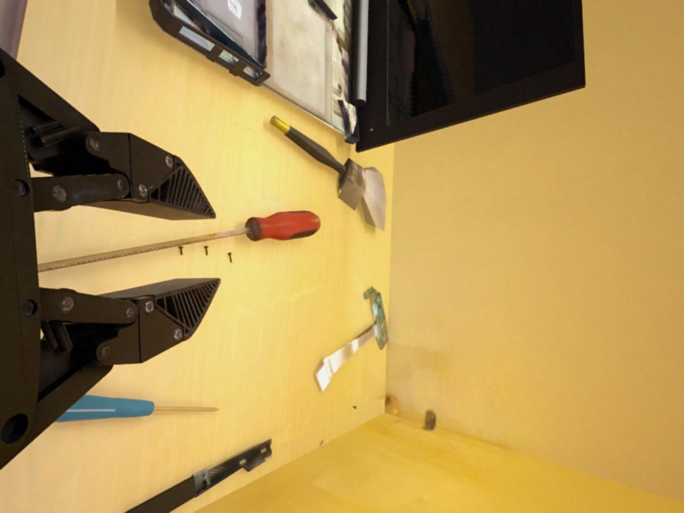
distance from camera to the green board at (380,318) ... 0.470m
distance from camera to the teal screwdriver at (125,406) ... 0.199m
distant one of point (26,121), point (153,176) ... point (153,176)
